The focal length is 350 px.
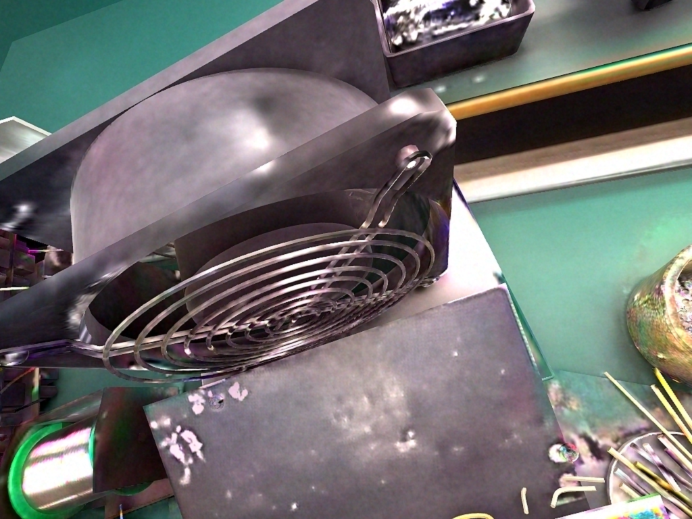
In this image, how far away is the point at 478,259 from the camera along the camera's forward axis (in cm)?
24.4

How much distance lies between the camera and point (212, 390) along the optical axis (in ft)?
0.763

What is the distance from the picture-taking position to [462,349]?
212 millimetres

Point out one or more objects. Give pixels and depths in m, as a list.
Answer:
- grey fan (333, 188): 0.106 m
- thin yellow stick (636, 403): 0.263 m

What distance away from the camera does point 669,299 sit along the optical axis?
244 mm

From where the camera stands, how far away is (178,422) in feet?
0.774

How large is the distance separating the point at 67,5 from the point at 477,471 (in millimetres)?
733

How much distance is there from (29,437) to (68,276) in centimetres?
30.9

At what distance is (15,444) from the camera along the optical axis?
29.3cm

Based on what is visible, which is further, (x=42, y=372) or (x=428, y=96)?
(x=42, y=372)

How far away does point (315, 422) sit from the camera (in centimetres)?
22.5

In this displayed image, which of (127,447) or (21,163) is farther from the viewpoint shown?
(127,447)

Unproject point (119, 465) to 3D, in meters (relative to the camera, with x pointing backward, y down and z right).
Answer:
(-0.273, 0.163, -0.178)

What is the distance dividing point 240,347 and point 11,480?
10.34 inches

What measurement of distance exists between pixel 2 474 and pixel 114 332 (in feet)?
0.966

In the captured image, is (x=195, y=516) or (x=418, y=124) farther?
(x=195, y=516)

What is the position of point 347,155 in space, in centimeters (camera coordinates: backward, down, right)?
(-9.6, -2.9, 0.0)

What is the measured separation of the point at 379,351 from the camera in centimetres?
21.8
